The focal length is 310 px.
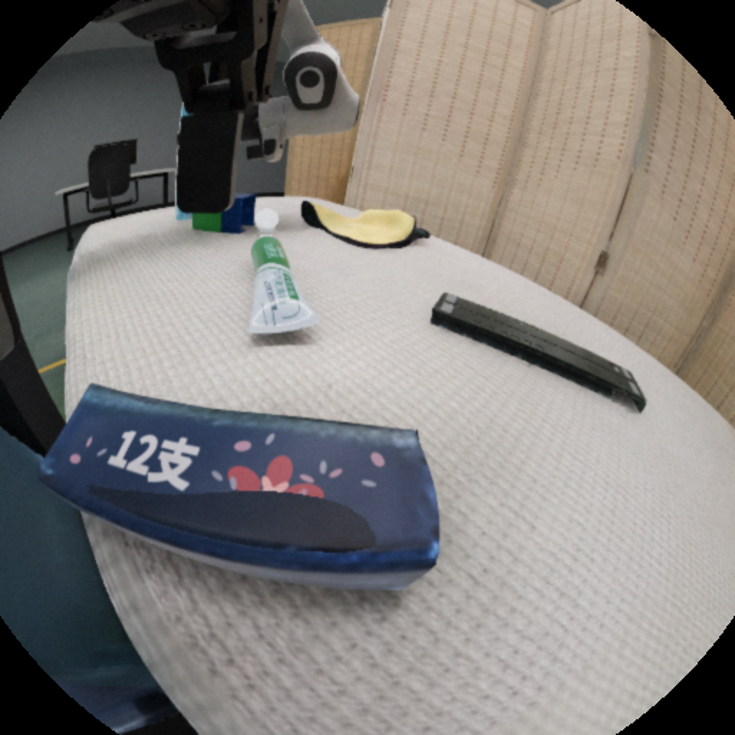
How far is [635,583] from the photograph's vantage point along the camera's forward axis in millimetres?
99

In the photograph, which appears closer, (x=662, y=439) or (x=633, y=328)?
(x=662, y=439)

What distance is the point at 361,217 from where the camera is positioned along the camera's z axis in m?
0.58

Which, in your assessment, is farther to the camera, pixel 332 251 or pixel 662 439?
pixel 332 251

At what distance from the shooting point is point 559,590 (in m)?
0.10

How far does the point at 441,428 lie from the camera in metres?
0.18

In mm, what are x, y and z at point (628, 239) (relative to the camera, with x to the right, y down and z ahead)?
(553, -273, 441)

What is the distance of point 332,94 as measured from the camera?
35.8 centimetres

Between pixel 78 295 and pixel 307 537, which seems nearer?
pixel 307 537

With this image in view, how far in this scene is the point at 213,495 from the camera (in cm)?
8.7

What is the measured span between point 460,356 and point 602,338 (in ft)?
1.14

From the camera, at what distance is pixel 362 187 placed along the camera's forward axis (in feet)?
2.77

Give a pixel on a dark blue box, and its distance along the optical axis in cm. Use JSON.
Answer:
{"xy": [310, 477], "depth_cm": 10.0}

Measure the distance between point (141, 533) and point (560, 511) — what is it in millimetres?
206

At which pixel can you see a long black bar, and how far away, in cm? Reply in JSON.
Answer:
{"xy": [570, 358], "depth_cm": 27.0}

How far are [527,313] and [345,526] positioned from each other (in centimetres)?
40.7

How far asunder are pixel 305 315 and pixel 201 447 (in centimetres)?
14.6

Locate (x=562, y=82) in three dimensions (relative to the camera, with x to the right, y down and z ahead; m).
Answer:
(0.546, -0.800, 0.459)

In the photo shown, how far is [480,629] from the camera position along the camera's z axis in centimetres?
8.7
